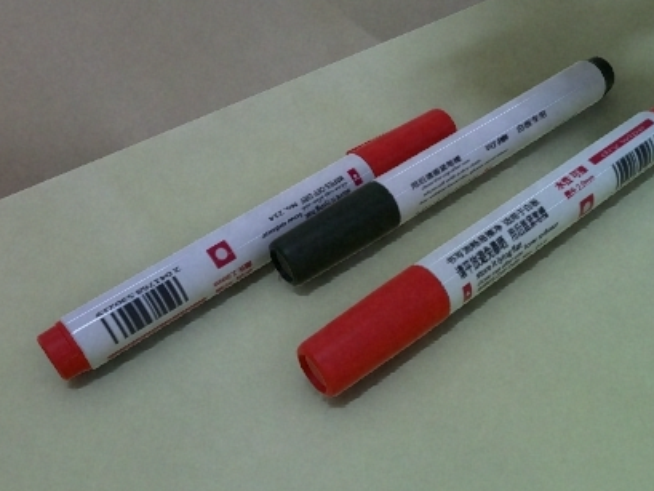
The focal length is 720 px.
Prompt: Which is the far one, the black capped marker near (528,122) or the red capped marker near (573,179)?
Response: The black capped marker

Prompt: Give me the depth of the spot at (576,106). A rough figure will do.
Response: 0.24 m

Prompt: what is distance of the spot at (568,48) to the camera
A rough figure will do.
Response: 0.29 m

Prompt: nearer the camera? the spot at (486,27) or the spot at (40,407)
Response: The spot at (40,407)

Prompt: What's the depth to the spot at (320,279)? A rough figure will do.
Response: 0.21 m

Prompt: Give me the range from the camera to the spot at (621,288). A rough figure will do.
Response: 0.18 m

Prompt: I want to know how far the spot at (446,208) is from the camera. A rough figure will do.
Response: 0.22 m

